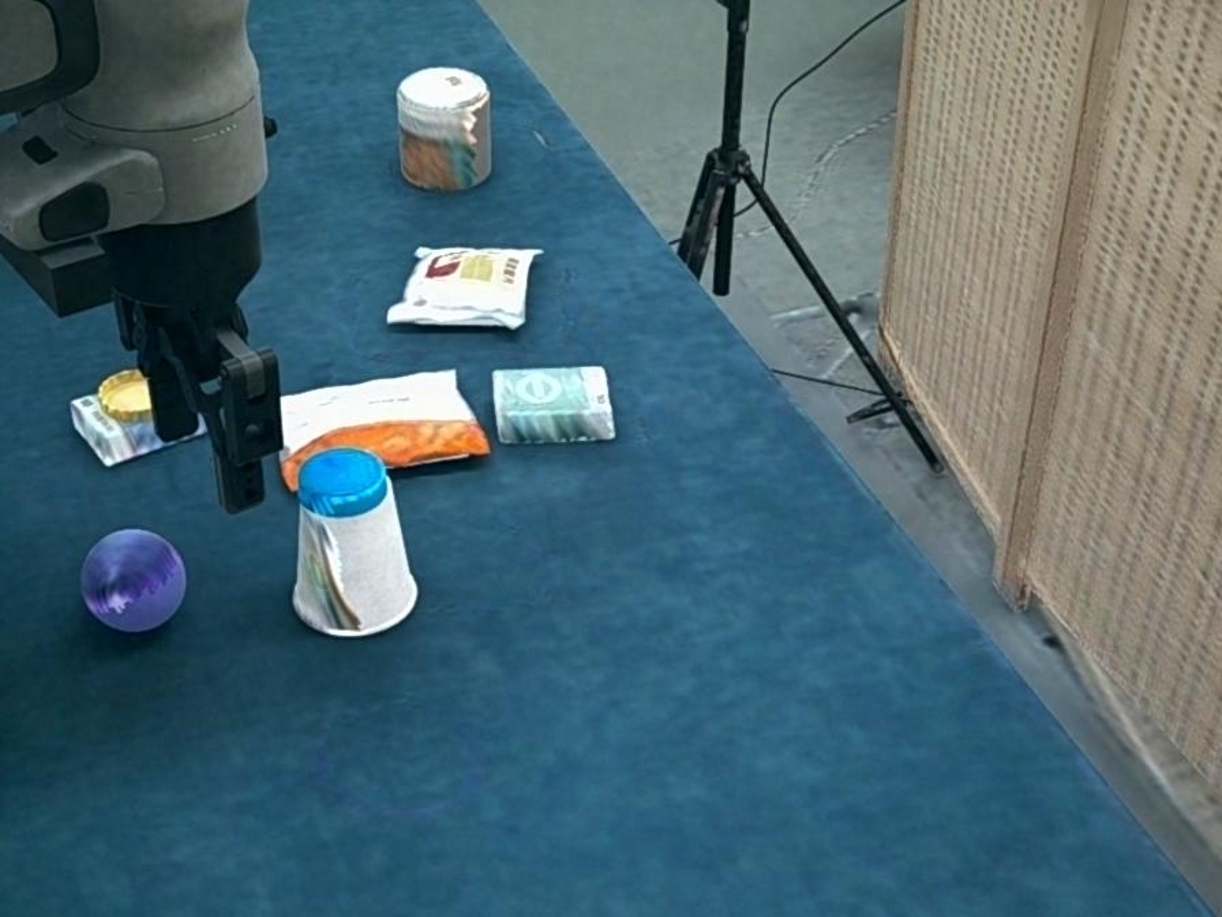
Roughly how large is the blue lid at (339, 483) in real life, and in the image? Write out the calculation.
True size ≈ 4.9 cm
Edges: (297, 483), (386, 483)
Size in the image = 386 - 297 = 89 px
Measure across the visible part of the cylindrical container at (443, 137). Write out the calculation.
True size ≈ 7.1 cm
Edges: (399, 137), (490, 137)
Size in the image = 490 - 399 = 91 px
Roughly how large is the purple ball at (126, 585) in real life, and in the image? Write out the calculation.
True size ≈ 5.6 cm
Edges: (96, 616), (168, 544)
Size in the image = √((168 - 96)² + (616 - 544)²) = 102 px
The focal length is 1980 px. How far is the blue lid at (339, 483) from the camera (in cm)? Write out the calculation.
Depth = focal length · true size / size in the image = 1980 · 4.9 / 89 = 109.0 cm
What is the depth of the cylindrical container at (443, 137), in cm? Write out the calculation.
Depth = focal length · true size / size in the image = 1980 · 7.1 / 91 = 154.5 cm
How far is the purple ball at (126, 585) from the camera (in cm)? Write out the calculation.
Depth = focal length · true size / size in the image = 1980 · 5.6 / 102 = 108.7 cm
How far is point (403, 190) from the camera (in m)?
1.557
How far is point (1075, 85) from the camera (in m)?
1.990
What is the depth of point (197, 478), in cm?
125.5
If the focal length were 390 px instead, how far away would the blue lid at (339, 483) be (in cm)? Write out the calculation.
Depth = focal length · true size / size in the image = 390 · 4.9 / 89 = 21.5 cm
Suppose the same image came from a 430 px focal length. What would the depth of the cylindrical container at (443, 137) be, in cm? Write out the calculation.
Depth = focal length · true size / size in the image = 430 · 7.1 / 91 = 33.5 cm
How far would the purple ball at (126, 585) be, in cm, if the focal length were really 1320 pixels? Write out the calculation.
Depth = focal length · true size / size in the image = 1320 · 5.6 / 102 = 72.5 cm
